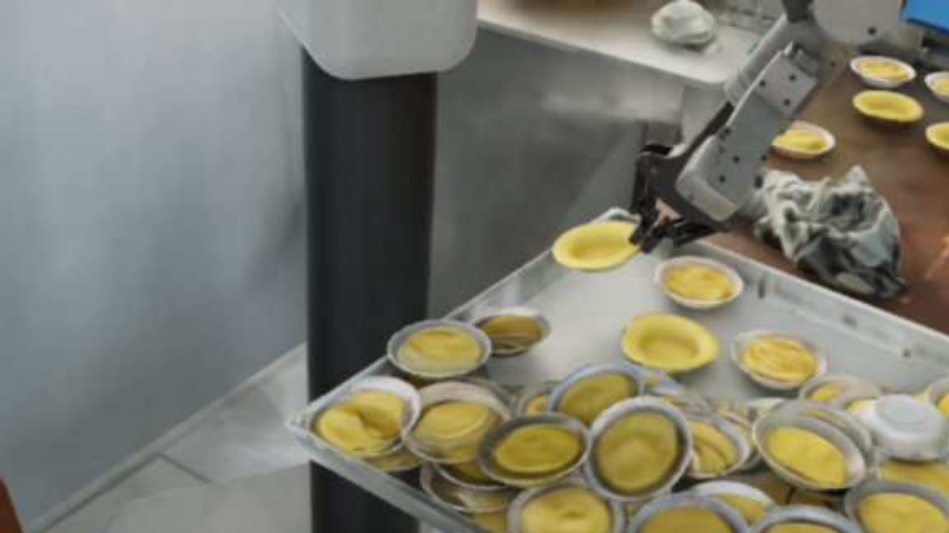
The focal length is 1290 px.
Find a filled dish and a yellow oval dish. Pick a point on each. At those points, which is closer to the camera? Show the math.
Filled dish: at (372, 415), depth ≈ 88.6 cm
Yellow oval dish: at (594, 251), depth ≈ 105.2 cm
Depths: 88.6 < 105.2
Answer: filled dish
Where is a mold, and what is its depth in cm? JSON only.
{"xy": [893, 436], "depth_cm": 88.9}
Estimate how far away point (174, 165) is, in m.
1.967
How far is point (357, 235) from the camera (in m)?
1.230
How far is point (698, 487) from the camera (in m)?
0.815
